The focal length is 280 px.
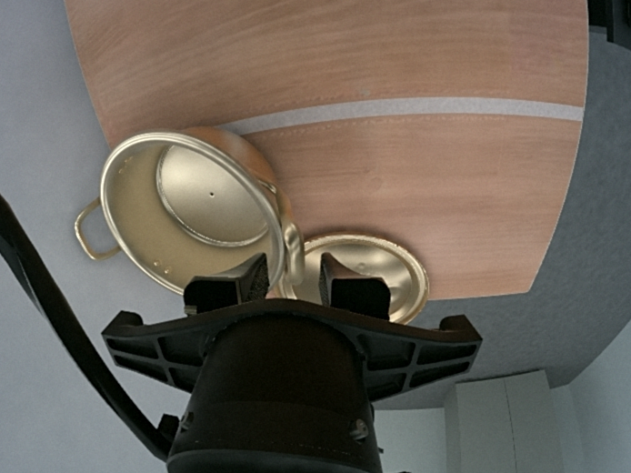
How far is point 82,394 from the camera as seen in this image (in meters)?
0.17

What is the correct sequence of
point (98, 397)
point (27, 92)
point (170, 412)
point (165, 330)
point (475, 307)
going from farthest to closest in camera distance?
point (475, 307) > point (170, 412) > point (98, 397) > point (27, 92) > point (165, 330)

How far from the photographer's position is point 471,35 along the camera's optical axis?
0.14 metres

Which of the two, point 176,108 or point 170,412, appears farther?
point 170,412

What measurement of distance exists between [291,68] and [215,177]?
11.3 cm

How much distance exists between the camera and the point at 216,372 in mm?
66

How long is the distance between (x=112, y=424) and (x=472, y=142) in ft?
1.39

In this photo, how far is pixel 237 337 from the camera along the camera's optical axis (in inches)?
3.06

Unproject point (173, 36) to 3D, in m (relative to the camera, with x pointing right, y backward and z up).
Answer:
(-0.109, -0.162, 0.154)

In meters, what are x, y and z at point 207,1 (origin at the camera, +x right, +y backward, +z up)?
(-0.076, -0.144, 0.168)

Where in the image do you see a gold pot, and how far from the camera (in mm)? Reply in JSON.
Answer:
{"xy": [179, 184], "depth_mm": 242}

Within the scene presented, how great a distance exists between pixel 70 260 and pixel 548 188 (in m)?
0.43

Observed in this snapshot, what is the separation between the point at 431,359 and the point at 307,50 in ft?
0.64

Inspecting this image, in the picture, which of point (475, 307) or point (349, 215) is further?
point (475, 307)

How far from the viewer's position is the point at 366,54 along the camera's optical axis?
162mm

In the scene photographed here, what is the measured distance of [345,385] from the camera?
6.7cm

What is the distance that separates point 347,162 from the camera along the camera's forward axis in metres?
0.22

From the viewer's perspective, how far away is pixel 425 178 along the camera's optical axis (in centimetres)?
21.4
